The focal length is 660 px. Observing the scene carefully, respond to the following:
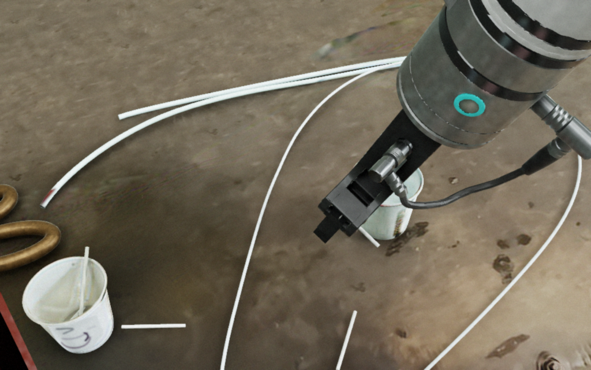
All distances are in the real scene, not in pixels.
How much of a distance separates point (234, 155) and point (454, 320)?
23.4 cm

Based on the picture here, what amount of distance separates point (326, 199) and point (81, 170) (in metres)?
0.292

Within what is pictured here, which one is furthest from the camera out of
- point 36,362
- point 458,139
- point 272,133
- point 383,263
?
point 272,133

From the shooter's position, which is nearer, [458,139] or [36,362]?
[458,139]

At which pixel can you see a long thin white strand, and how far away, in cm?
[241, 284], 47.4 cm

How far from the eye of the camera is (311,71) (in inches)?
25.38

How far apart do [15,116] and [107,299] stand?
0.271m

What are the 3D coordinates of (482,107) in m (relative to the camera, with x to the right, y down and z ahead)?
(0.076, -0.032, 0.269)

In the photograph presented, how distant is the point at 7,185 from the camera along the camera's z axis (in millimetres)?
544

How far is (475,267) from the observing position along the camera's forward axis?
1.565 ft

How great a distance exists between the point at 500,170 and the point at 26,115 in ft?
1.417

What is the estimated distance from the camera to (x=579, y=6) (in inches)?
8.58

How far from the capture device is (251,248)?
49.6cm

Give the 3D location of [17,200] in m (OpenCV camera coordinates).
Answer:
(-0.227, 0.013, 0.537)

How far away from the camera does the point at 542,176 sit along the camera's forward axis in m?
0.534

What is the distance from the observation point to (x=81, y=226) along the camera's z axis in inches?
20.60

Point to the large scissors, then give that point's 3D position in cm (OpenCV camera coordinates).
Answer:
(15,261), at (-20.4, 5.6, 48.1)

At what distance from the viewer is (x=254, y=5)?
73.1cm

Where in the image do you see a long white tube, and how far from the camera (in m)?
[322, 73], 0.634 m

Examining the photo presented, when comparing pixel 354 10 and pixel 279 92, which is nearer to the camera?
pixel 279 92
